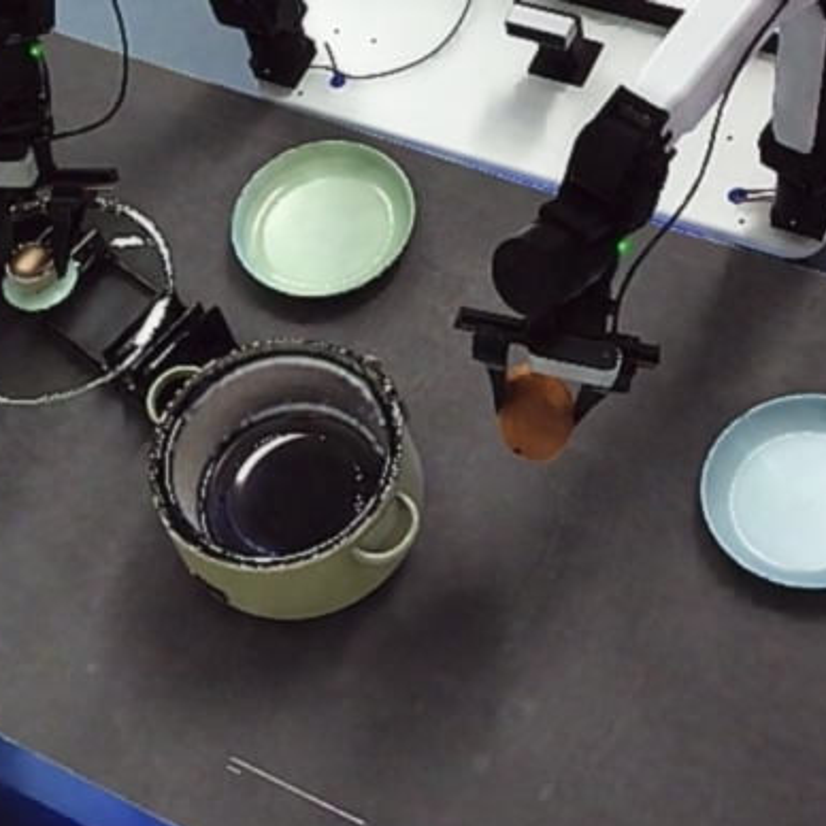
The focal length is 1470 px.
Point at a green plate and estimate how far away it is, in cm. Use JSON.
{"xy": [309, 235], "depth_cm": 158.5}
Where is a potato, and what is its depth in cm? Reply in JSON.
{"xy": [546, 414], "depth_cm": 124.2}
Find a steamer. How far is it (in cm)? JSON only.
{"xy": [301, 509], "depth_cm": 141.0}
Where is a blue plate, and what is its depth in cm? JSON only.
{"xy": [801, 529], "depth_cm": 135.9}
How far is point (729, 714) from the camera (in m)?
1.31
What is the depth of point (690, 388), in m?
1.44
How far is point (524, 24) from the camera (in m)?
1.49
